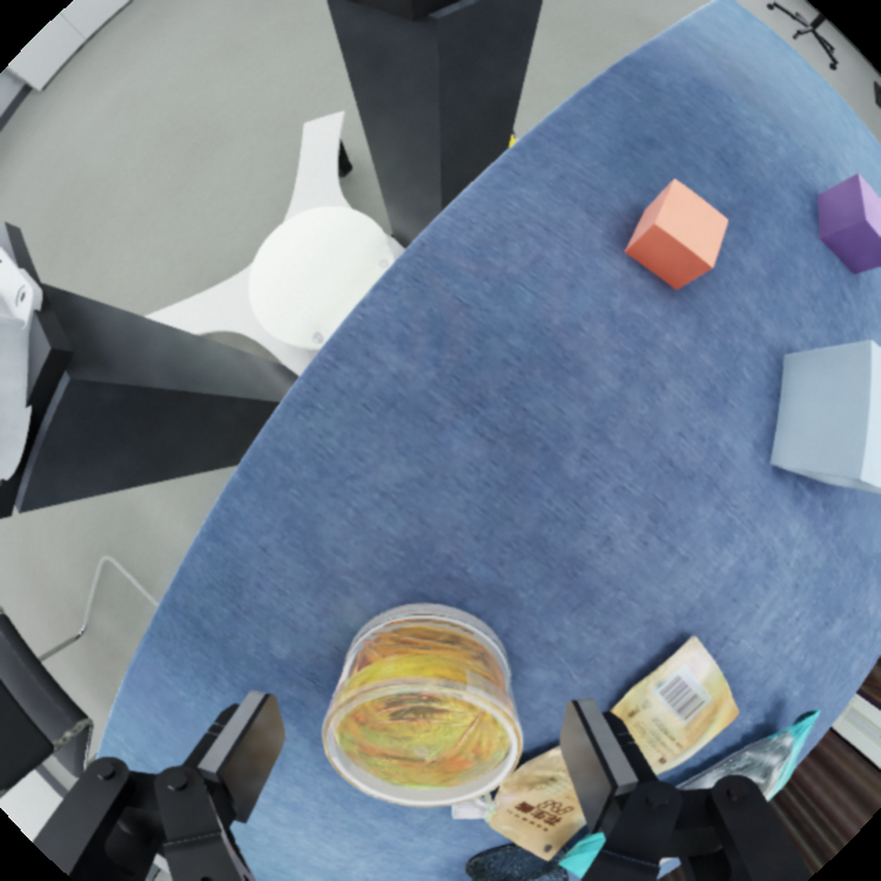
- lens-to-purple cube at <832, 234> distance: 15 centimeters
- lens-to-orange cube at <676, 219> distance: 14 centimeters
- lens-to-orange pouch at <693, 709> distance: 17 centimeters
- lens-to-surface at <653, 179> distance: 17 centimeters
- lens-to-surface at <156, 646> distance: 19 centimeters
- lens-to-surface at <872, 384> distance: 11 centimeters
- the purple cube at <832, 234> lateral side relative to the gripper: right
